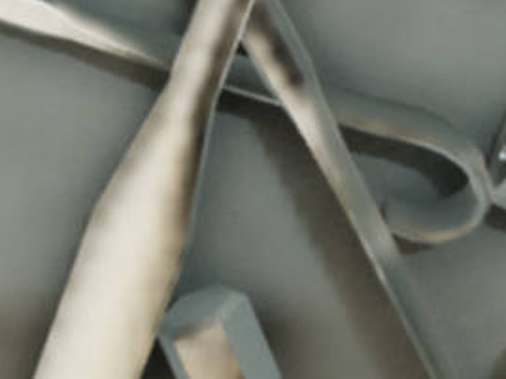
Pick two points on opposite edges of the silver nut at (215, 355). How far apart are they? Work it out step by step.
Actual size ≈ 1.1 cm
Endpoints: (174, 373), (264, 334)
Size in pixels = sqrt((264 - 174)^2 + (373 - 334)^2) = 98 px
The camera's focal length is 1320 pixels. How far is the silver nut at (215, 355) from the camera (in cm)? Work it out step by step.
Depth = focal length * actual size / size in pixels = 1320 * 1.1 / 98 = 14.8 cm
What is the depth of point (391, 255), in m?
0.141
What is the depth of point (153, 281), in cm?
13.8
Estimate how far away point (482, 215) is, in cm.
14.4
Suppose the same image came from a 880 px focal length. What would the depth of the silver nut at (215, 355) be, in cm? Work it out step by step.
Depth = focal length * actual size / size in pixels = 880 * 1.1 / 98 = 9.9 cm
